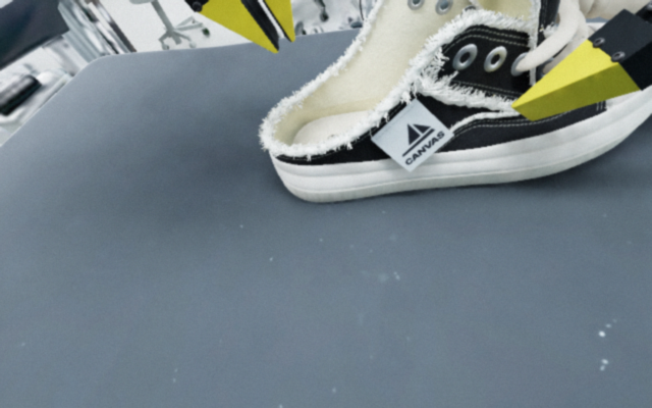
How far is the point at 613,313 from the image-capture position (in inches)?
5.39

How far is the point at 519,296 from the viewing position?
14.8cm

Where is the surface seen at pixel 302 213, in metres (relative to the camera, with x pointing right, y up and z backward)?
(-0.018, -0.007, -0.201)

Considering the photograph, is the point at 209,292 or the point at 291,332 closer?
the point at 291,332

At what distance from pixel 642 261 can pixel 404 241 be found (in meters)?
0.125

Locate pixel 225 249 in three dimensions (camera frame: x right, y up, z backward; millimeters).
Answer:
(-73, -33, -196)

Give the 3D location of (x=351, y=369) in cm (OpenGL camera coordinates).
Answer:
(1.4, -8.8, -14.3)

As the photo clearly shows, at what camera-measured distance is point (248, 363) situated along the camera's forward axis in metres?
0.153

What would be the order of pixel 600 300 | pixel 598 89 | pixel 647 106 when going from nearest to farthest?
pixel 598 89, pixel 600 300, pixel 647 106

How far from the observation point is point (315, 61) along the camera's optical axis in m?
0.310

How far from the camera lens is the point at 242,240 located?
0.197 m

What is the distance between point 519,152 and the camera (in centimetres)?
16.5

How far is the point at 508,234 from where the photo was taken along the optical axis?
6.59 inches

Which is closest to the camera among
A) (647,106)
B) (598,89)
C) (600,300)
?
(598,89)

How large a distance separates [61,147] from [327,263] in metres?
0.342

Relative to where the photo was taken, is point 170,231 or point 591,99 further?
point 170,231

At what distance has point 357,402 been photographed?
0.135m

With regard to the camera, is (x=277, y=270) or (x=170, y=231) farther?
(x=170, y=231)

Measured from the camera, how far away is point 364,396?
13.6cm

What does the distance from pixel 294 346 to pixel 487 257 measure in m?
0.126

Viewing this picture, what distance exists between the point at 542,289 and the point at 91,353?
275 mm

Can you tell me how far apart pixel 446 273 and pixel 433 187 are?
0.202 ft

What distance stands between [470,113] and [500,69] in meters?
0.024
